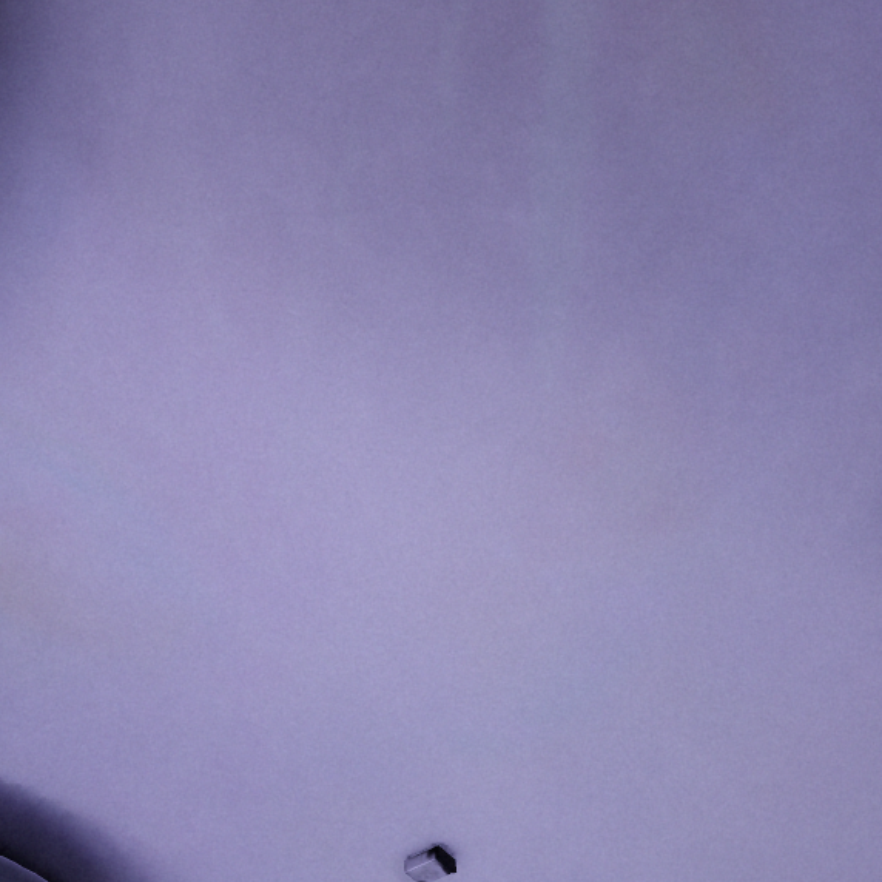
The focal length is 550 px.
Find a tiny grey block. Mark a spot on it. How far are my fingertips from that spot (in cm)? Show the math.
Where the fingertips would meet: at (427, 875), depth ≈ 7.9 cm
Tiny grey block: at (426, 861), depth ≈ 22.4 cm
Forward = object depth - fingertip depth = 22.4 - 7.9 = 14.5 cm
Right of the fingertips ≈ 0.7 cm
Down from the fingertips ≈ 10.0 cm
Straight-line distance = √(forward² + right² + down²) = √(14.5² + 0.7² + 10.0²) = 17.6 cm
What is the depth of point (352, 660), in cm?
18.7
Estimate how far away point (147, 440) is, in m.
0.154
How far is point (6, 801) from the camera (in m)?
0.217
